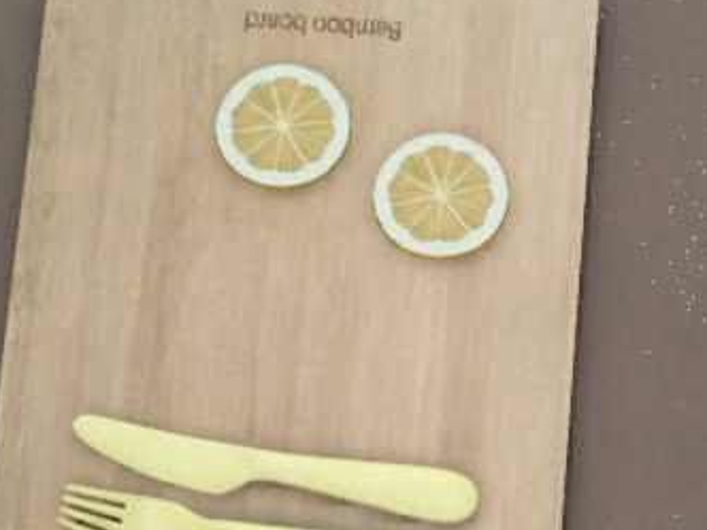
Seen from the camera, the yellow knife at (435,490) lies at a depth of 2.04 m.
The spot at pixel (392,511) appears at a camera distance of 2.04 m.
Straight-line distance, the spot at pixel (627,450) to the yellow knife at (435,490): 0.09 m.
The range from the camera to the spot at pixel (676,18) is 2.16 m.
The camera is separated from the spot at pixel (167,341) by 2.08 m.
Measured point to point, the spot at pixel (167,341) and the spot at pixel (676,18) are 0.27 m apart.
Going straight from the spot at pixel (392,511) to the spot at pixel (691,92) covers 0.24 m.
